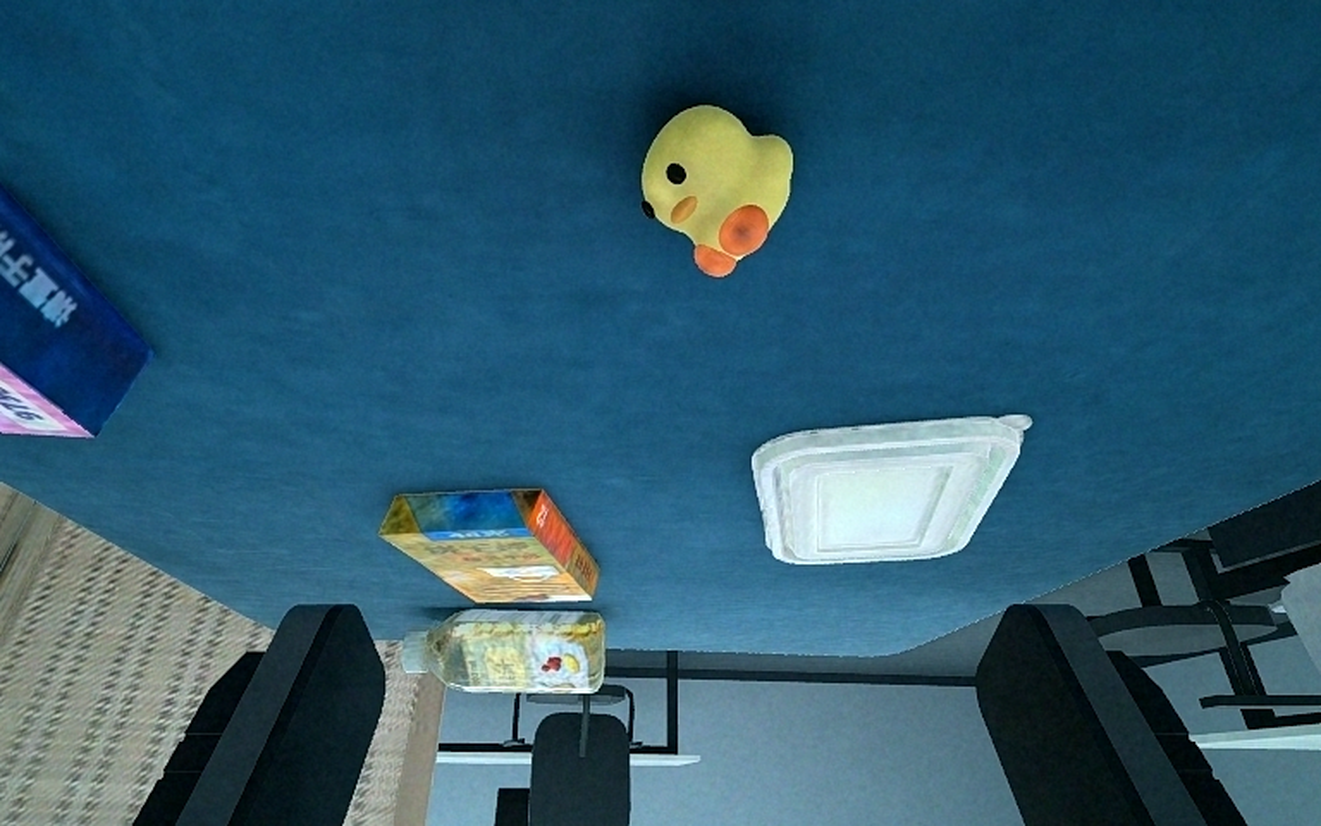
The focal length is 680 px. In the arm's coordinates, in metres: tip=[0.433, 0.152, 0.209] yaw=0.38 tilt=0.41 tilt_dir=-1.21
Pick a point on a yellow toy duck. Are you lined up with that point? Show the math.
Yellow toy duck: pixel (725, 205)
Going straight down, the gripper lands at: (676, 76)
Offset right in the picture ~ 0.012 m
Offset up in the picture ~ -0.014 m
Picture right, in the arm's axes = (cos(yaw), sin(yaw)) = (cos(0.38), sin(0.38)) = (0.929, 0.371)
Picture up, in the arm's axes = (-sin(yaw), cos(yaw)) = (-0.371, 0.929)
Move = offset right * picture right + offset up * picture up = 0.012 * (0.929, 0.371) + (-0.014) * (-0.371, 0.929) = (0.016, -0.009) m
Goal = tip + move = (0.433, 0.152) + (0.016, -0.009) = (0.449, 0.143) m
Length of the move = sqrt(0.016**2 + (-0.009)**2) = 0.018 m
Lined up (within 0.02 m)? 0.018 < 0.02, so yes
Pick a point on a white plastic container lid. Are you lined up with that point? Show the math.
White plastic container lid: pixel (955, 468)
Going straight down, the gripper lands at: (676, 76)
Offset right in the picture ~ 0.135 m
Offset up in the picture ~ -0.195 m
Picture right, in the arm's axes = (cos(yaw), sin(yaw)) = (cos(0.38), sin(0.38)) = (0.929, 0.371)
Picture up, in the arm's axes = (-sin(yaw), cos(yaw)) = (-0.371, 0.929)
Move = offset right * picture right + offset up * picture up = 0.135 * (0.929, 0.371) + (-0.195) * (-0.371, 0.929) = (0.198, -0.131) m
Goal = tip + move = (0.433, 0.152) + (0.198, -0.131) = (0.631, 0.021) m
Length of the move = sqrt(0.198**2 + (-0.131)**2) = 0.237 m
Lined up (within 0.02 m)? 0.237 >= 0.02, so no
